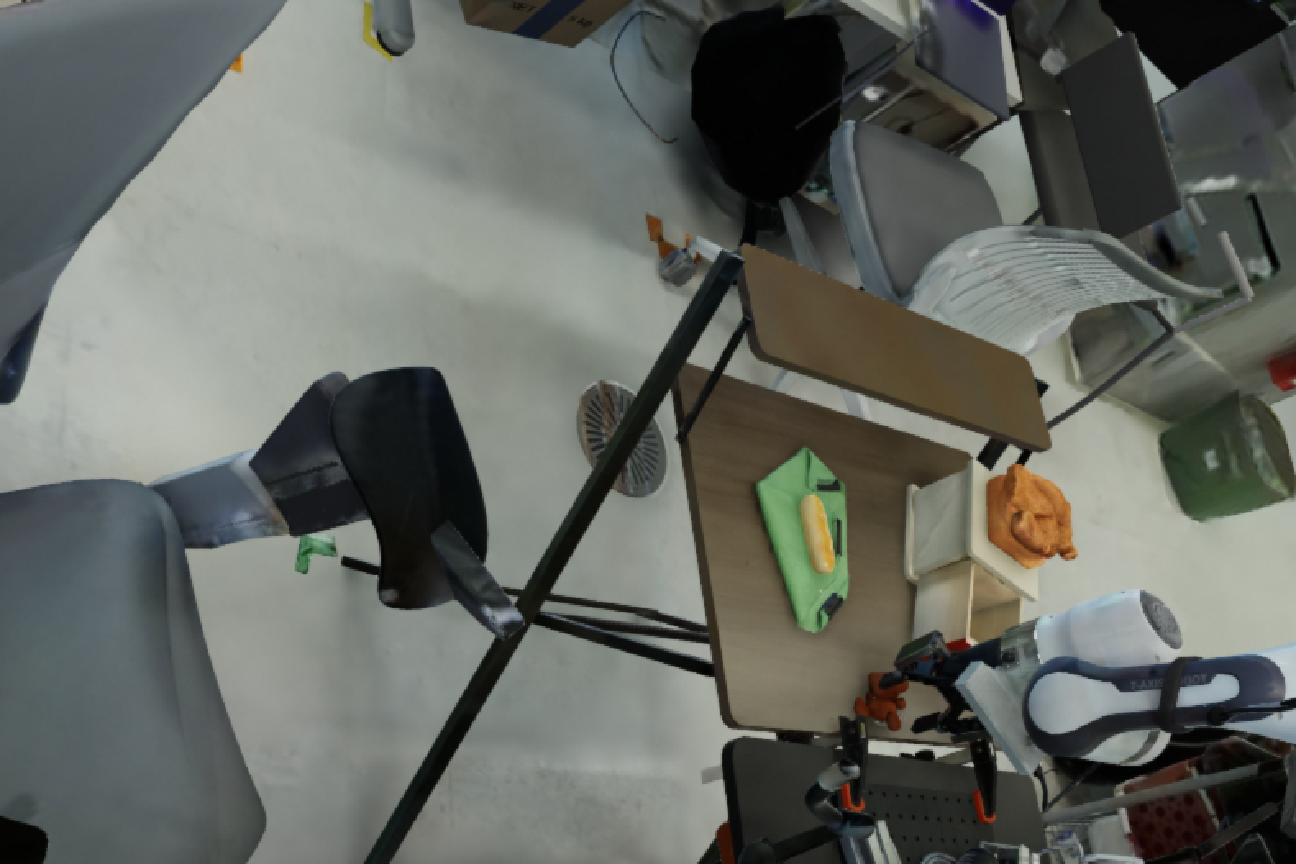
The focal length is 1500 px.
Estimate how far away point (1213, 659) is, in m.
1.419
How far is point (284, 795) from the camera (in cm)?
204.1
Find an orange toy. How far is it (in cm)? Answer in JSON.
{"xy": [1019, 515], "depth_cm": 190.6}
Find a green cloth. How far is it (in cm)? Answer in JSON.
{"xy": [789, 541], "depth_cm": 179.9}
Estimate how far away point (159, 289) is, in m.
2.173
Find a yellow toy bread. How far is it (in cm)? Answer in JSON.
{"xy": [817, 523], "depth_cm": 182.2}
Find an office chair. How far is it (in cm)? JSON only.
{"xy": [908, 236], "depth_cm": 282.4}
